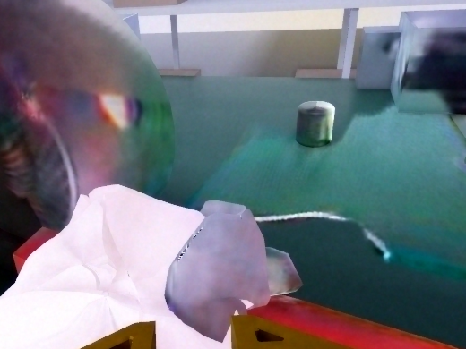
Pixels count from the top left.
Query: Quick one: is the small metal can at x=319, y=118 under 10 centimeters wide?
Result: yep
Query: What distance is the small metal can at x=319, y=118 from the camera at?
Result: 61.5 centimeters
